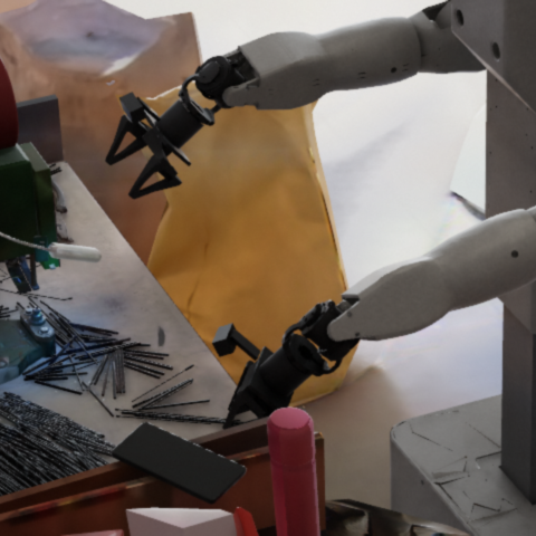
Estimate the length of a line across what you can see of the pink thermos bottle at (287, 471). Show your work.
Actual size ≈ 5.7 cm
Edges: (271, 473), (315, 470)
Size in the image = √((315 - 271)² + (473 - 470)²) = 44 px
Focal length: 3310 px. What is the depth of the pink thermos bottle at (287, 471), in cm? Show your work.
Distance from the camera = focal length · actual size / size in the image = 3310 · 5.7 / 44 = 428.8 cm
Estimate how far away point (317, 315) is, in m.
4.486
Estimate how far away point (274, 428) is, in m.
4.216
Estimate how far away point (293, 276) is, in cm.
590.0
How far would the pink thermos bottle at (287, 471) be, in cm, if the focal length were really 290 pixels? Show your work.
Distance from the camera = focal length · actual size / size in the image = 290 · 5.7 / 44 = 37.6 cm
